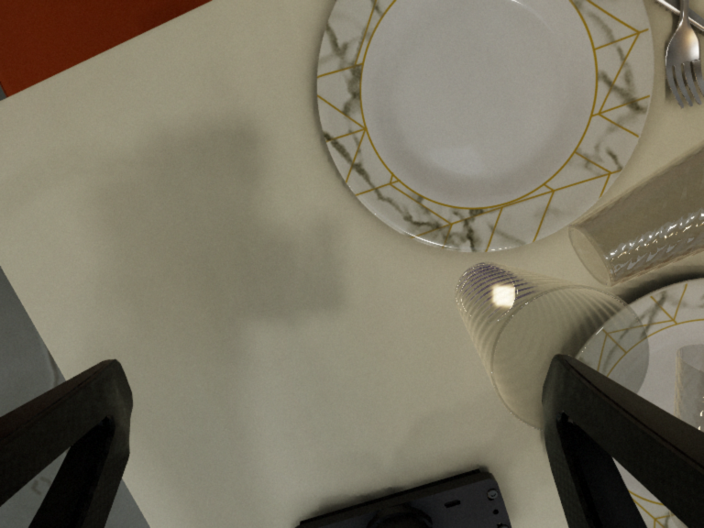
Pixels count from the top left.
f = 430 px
Q1. How far do the fingertips need to slide left or right to match up with the silver fork? Give it in m. Answer in a sentence.
A1. Centering the tool tip on the silver fork calls for a sideways translation of 0.273 m to the right.

Q2. How far do the fingertips need to slide left or right to match up with the spot at pixel (475, 412)? Give it in m. Answer in a sentence.
A2. Centering the tool tip on the spot at pixel (475, 412) calls for a sideways translation of 0.121 m to the right.

Q3. How far do the fingertips need to slide left or right to match up with the spot at pixel (523, 426)? Give it in m. Answer in a sentence.
A3. Centering the tool tip on the spot at pixel (523, 426) calls for a sideways translation of 0.166 m to the right.

Q4. How far do the fingertips need to slide left or right to match up with the spot at pixel (516, 467)? Give it in m. Answer in a sentence.
A4. Centering the tool tip on the spot at pixel (516, 467) calls for a sideways translation of 0.162 m to the right.

Q5. Would the gripper still be short of the silver fork after advancing 0.5 m in the direction it points? Yes or no?
A5. no

Q6. How far past the fingertips, in the pointing direction, is the spot at pixel (516, 467)? Give it in m. Answer in a sentence.
A6. Depth-wise, along the approach, the spot at pixel (516, 467) lies in front of the fingers by 0.175 m.

Q7. In the tool frame, what's the up-or-down component of the offset to the silver fork from the tool axis? Give it in m. Answer in a sentence.
A7. To bring the jaws onto the silver fork vertically in the wrist view, the gripper should travel 0.044 m up.

